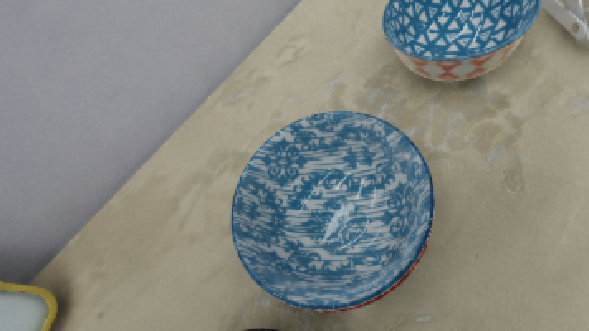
Comparing pixel (x=315, y=328) with pixel (x=111, y=300), the object at greater depth is pixel (x=111, y=300).
The camera's distance to pixel (x=465, y=305) comes out to 0.181 m.
Between pixel (x=513, y=181) and pixel (x=105, y=242), the lens is nearest to pixel (x=513, y=181).
The real-world distance between pixel (x=315, y=328) and pixel (x=513, y=181) is approximately 0.174 m.
Going straight from the blue patterned bowl at (x=344, y=244) to pixel (x=320, y=108) covers 0.150 m.
The blue patterned bowl at (x=344, y=244) sits 0.208 m from the camera.
